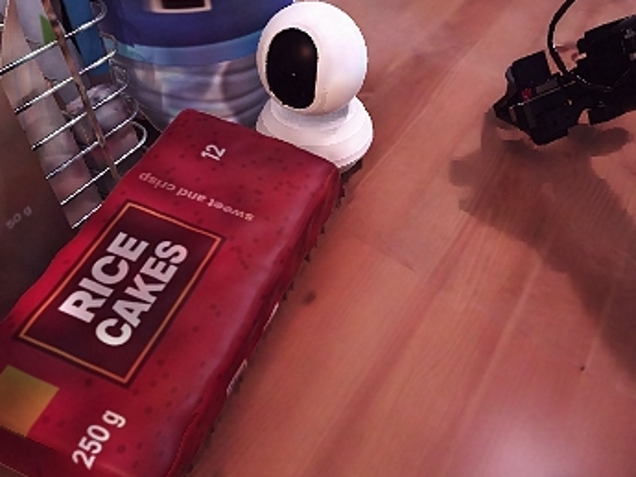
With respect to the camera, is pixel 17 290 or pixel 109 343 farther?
pixel 17 290

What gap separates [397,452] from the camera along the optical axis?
0.893 ft

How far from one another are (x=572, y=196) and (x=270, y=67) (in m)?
0.235

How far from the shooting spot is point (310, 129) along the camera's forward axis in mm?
376

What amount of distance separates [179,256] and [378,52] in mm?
319

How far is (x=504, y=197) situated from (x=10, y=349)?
1.046 feet

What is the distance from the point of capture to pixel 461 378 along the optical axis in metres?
0.297

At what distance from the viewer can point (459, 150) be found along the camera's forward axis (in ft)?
1.396

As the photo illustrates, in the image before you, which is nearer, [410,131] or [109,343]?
[109,343]

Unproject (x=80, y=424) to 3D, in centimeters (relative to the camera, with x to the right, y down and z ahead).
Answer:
(-10.6, 8.3, 25.1)

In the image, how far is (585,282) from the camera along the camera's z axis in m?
0.338

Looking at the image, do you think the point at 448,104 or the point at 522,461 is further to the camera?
the point at 448,104

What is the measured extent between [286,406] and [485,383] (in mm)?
110

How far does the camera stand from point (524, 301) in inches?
12.99

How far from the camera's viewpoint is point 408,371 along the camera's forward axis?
30.1 centimetres

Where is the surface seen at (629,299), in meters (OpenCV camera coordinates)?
(0.196, 0.038, 0.329)

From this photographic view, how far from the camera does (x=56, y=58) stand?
0.326 m
